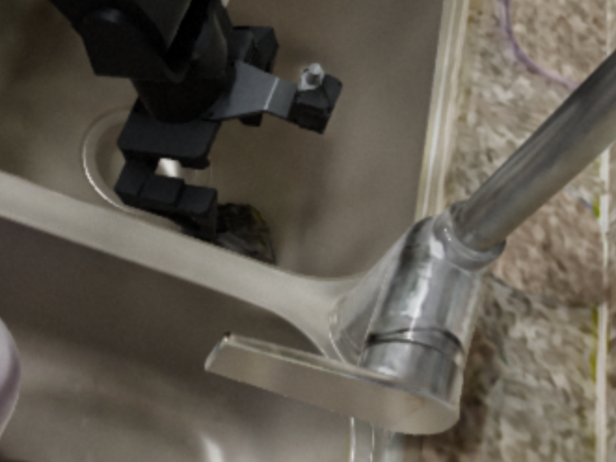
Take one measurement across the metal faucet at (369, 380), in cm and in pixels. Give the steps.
Physical size ~ 10.8 cm
Opposite edges: (214, 349), (459, 398)
Size in pixels = sqrt((459 - 214)**2 + (398 - 349)**2) = 250 px
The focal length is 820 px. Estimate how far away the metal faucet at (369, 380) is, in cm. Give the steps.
Distance = focal length * physical size / size in pixels = 820 * 10.8 / 250 = 35.4 cm
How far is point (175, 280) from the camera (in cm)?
46.9
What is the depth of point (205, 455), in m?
0.582
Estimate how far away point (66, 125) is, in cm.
69.4
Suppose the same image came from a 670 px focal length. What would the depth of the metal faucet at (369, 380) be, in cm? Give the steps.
Distance = focal length * physical size / size in pixels = 670 * 10.8 / 250 = 28.9 cm
